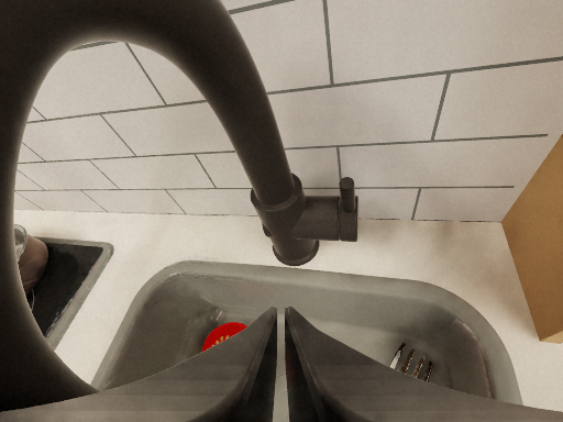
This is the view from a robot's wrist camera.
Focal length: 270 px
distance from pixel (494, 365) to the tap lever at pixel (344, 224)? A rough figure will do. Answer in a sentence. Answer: That's roughly 10 centimeters.
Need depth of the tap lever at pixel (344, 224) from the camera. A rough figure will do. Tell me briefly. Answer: 16 centimeters or so.
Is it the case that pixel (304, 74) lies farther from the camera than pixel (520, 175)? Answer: No.
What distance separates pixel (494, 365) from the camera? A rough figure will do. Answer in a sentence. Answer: Pixel (494, 365) sits about 14 centimeters away.
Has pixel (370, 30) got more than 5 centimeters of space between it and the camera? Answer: Yes.
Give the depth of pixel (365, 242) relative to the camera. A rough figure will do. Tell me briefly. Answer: About 20 centimeters from the camera.
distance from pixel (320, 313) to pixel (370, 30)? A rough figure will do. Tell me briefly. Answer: Estimated: 19 centimeters.
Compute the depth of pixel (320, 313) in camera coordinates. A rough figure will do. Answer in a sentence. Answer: Pixel (320, 313) sits about 22 centimeters away.
